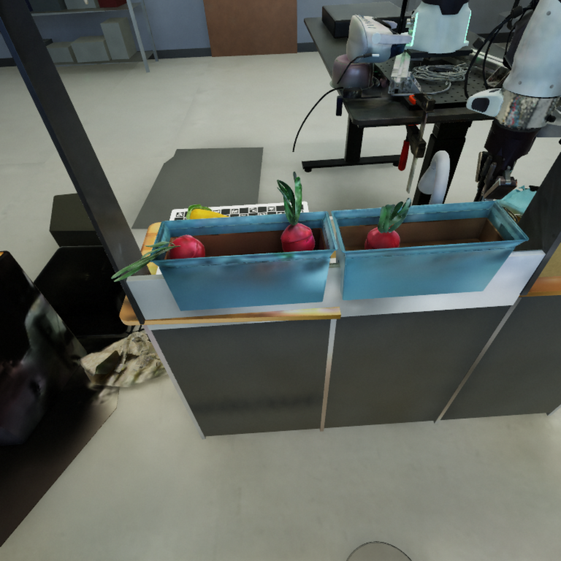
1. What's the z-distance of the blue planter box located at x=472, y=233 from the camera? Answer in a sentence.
From where the picture was taken, the blue planter box located at x=472, y=233 is about 584mm away.
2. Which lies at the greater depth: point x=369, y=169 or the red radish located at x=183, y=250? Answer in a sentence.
Comparing point x=369, y=169 with the red radish located at x=183, y=250, the object at greater depth is point x=369, y=169.
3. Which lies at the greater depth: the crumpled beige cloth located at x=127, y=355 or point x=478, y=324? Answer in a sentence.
Of the crumpled beige cloth located at x=127, y=355 and point x=478, y=324, the camera is farther from the crumpled beige cloth located at x=127, y=355.
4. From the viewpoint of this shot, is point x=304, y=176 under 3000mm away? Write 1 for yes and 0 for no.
1
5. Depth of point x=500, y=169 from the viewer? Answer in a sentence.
The camera's distance to point x=500, y=169 comes out to 645mm.
